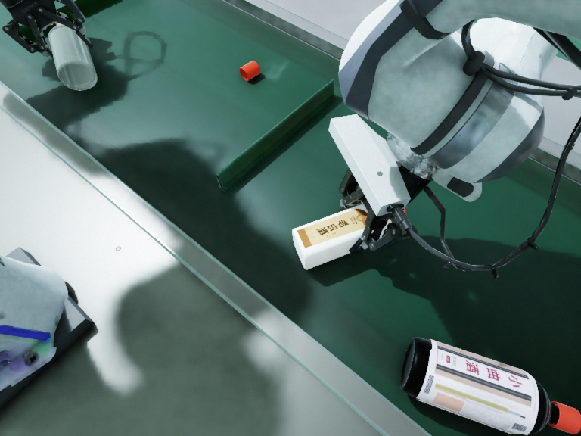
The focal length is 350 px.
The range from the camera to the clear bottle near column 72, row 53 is 75.2 cm.
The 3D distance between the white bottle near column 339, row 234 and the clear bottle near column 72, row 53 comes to 65.5 cm.
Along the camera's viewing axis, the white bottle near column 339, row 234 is 51.5 cm out.
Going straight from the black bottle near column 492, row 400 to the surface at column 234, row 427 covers 30.8 cm.
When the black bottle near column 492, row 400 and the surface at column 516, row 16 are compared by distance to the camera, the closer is the surface at column 516, row 16.
